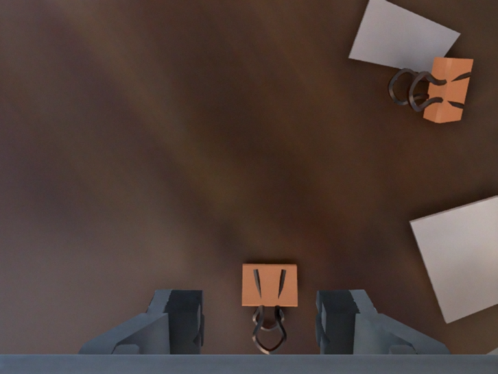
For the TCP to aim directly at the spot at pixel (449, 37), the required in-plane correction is 2.3 inches to the right and 3.3 inches up.
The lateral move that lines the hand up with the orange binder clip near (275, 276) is 0.2 inches to the right.
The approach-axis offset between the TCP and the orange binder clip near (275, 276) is 0.5 inches.
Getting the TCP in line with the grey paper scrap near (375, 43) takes 1.4 inches to the right and 3.3 inches up.
